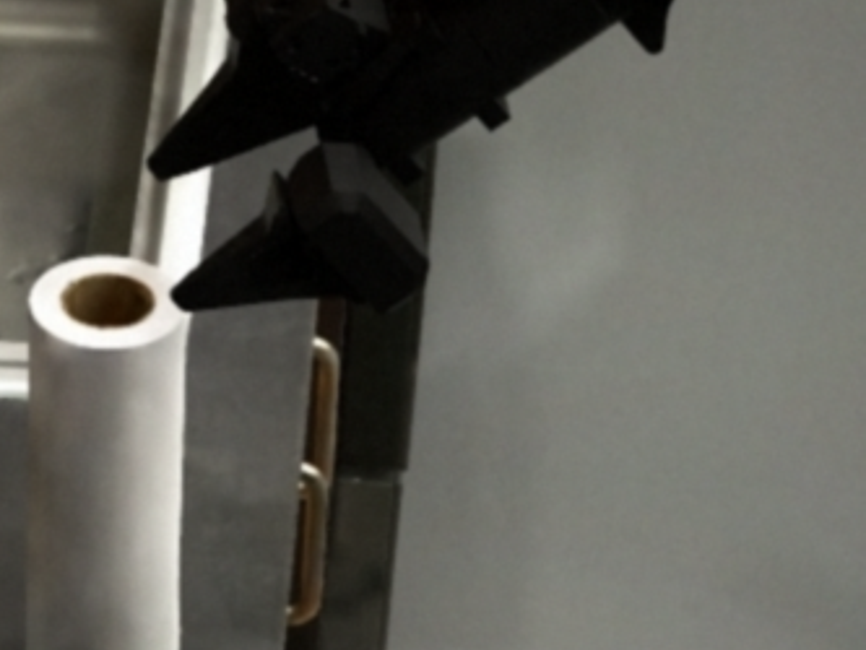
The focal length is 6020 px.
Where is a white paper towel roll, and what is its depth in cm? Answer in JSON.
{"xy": [100, 360], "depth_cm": 248.1}
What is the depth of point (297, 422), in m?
2.78
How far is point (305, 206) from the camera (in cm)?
229.8
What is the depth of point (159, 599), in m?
2.57
